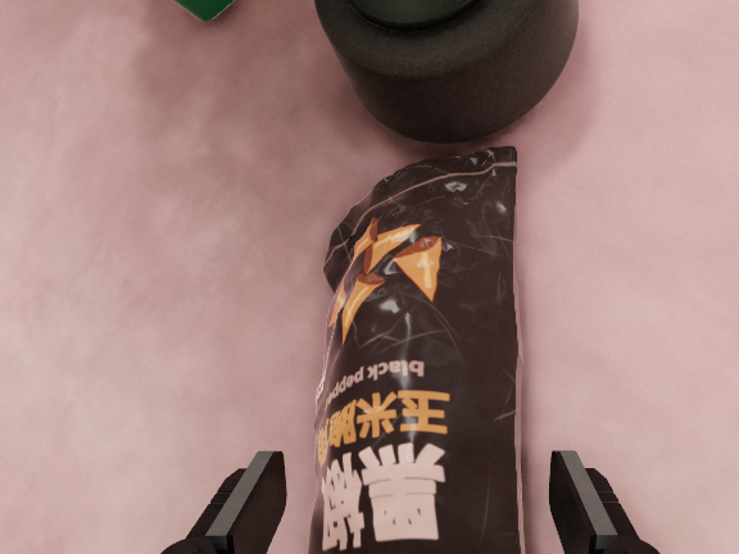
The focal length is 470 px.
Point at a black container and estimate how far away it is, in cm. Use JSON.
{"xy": [435, 76], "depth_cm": 15.0}
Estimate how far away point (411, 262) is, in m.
0.16
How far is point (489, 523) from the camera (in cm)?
15.5
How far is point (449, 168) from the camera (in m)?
0.18
